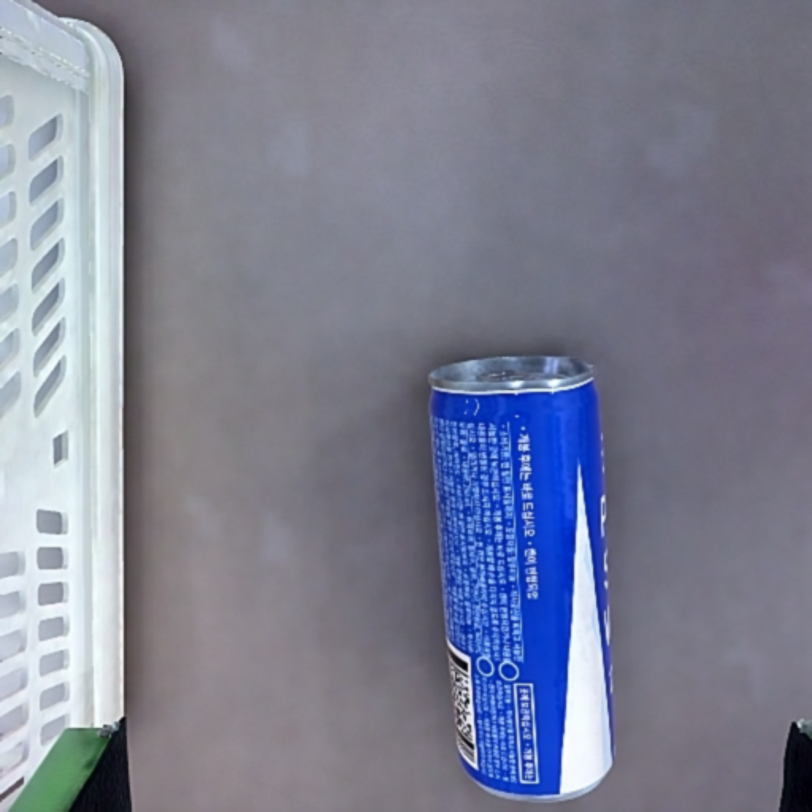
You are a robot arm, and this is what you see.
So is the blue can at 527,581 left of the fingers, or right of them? right
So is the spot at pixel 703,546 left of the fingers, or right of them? right
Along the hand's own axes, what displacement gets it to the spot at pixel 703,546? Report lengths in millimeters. right by 98 millimeters, then down by 36 millimeters, then forward by 171 millimeters
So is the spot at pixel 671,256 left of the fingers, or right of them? right
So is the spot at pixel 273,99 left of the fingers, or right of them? left
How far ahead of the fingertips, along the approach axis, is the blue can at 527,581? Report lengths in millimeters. 118 millimeters
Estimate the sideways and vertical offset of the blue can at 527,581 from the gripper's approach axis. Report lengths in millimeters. right by 28 millimeters, then down by 26 millimeters
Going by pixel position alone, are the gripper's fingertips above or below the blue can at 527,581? below
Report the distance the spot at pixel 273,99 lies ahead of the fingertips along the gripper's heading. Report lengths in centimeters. 17.2 centimeters
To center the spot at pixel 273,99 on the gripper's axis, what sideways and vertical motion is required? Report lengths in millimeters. left by 49 millimeters, then up by 114 millimeters
